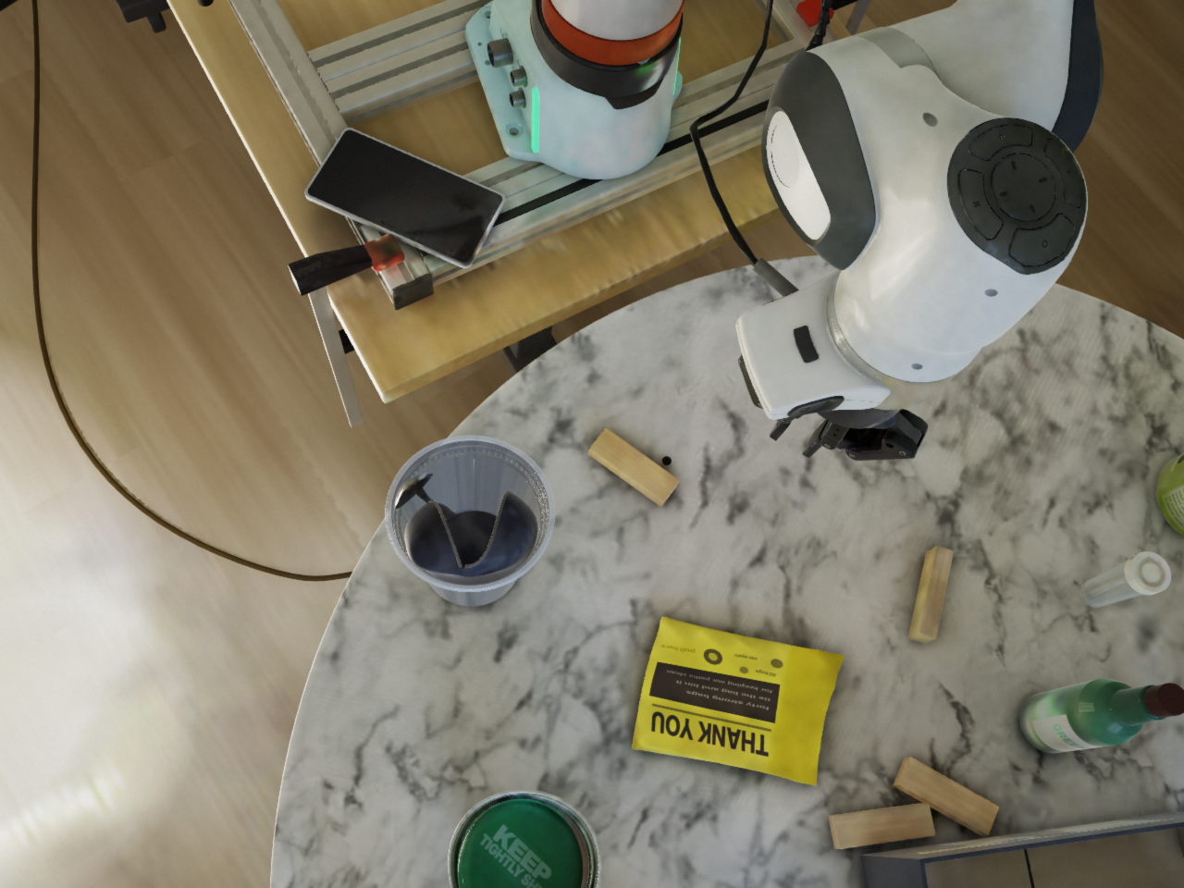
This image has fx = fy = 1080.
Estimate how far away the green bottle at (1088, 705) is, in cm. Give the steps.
Physical size ≈ 4.6 cm
Edge pixels: (1083, 682), (1099, 747)
Size in pixels = √((1099 − 1083)² + (747 − 682)²) = 67 px
Depth = focal length × physical size ÷ size in pixels = 1080 × 4.6 ÷ 67 = 74.1 cm
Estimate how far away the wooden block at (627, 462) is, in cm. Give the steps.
Physical size ≈ 7.6 cm
Edge pixels: (595, 439), (670, 493)
Size in pixels = √((670 − 595)² + (493 − 439)²) = 92 px
Depth = focal length × physical size ÷ size in pixels = 1080 × 7.6 ÷ 92 = 89.2 cm
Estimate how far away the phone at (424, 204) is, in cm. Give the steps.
Physical size ≈ 16.2 cm
Edge pixels: (323, 160), (488, 233)
Size in pixels = √((488 − 323)² + (233 − 160)²) = 180 px
Depth = focal length × physical size ÷ size in pixels = 1080 × 16.2 ÷ 180 = 97.2 cm
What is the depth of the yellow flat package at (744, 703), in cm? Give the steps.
Physical size ≈ 14.2 cm
Edge pixels: (643, 682), (824, 720)
Size in pixels = √((824 − 643)² + (720 − 682)²) = 185 px
Depth = focal length × physical size ÷ size in pixels = 1080 × 14.2 ÷ 185 = 82.9 cm
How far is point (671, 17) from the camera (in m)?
0.85
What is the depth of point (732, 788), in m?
0.83
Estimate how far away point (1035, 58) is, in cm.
54.7
